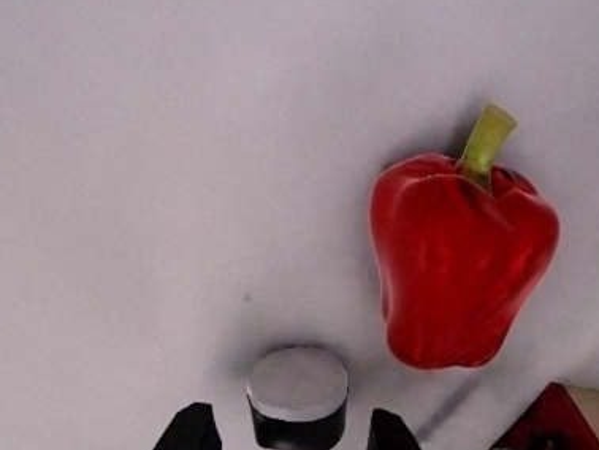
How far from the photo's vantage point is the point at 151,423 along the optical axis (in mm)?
165

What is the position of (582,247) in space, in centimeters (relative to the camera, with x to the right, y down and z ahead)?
(11.3, 1.1, 11.9)

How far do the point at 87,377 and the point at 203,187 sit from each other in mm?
123

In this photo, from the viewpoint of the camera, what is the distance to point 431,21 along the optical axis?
0.310 feet

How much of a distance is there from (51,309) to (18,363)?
0.065 metres

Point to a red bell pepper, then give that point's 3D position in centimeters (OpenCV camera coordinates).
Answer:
[460,306], at (3.5, 1.8, 7.5)

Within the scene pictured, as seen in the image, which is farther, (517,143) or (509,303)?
(517,143)

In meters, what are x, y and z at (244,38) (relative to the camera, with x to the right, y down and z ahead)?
(-0.017, -0.055, 0.100)

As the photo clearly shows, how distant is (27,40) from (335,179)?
0.125 m

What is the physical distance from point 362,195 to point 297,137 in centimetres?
2.7

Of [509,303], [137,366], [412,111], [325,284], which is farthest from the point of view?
[137,366]

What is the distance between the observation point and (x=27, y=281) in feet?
0.451

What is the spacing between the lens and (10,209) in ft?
0.410

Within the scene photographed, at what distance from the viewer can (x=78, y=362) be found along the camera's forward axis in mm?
153

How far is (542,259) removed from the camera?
73 millimetres

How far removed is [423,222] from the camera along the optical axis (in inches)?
2.94

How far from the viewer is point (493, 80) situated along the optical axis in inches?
3.92

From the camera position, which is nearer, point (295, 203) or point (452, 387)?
point (295, 203)
